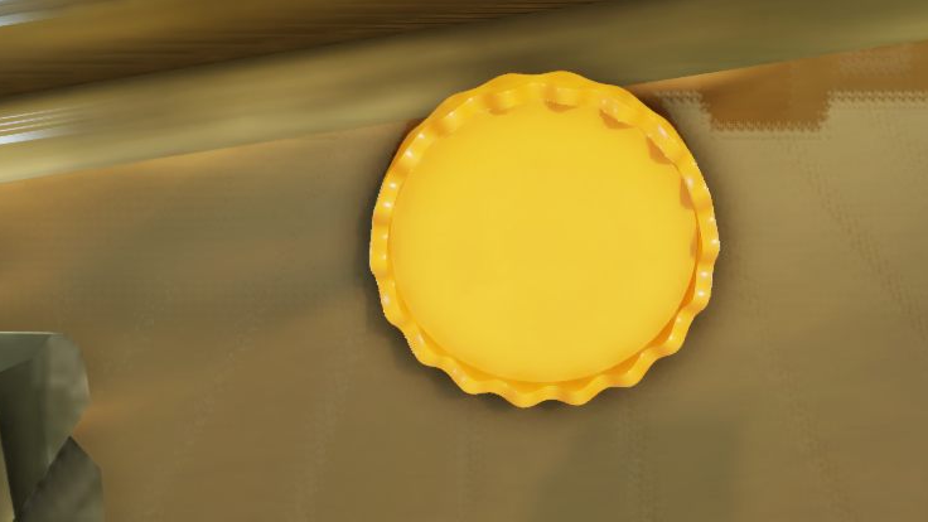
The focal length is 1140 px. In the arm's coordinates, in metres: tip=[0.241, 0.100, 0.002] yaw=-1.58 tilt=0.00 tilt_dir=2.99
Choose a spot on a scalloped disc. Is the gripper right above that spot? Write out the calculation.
Scalloped disc: at (555, 218)
Spot straight below the gripper: (526, 202)
Error right in the picture ≈ 0.003 m
Error up in the picture ≈ -0.002 m
Picture right, in the arm's axes = (cos(yaw), sin(yaw)) = (cos(-1.58), sin(-1.58)) = (-0.009, -1.000)
Picture up, in the arm's axes = (-sin(yaw), cos(yaw)) = (1.000, -0.009)
Move = error right × picture right + error up × picture up = 0.003 × (-0.009, -1.000) + (-0.002) × (1.000, -0.009) = (-0.002, -0.003) m
New position = tip + move = (0.241, 0.100) + (-0.002, -0.003) = (0.239, 0.097) m
Length of the move = √((-0.002)² + (-0.003)²) = 0.004 m
Lined up (within 0.02 m)? 0.004 < 0.02, so yes
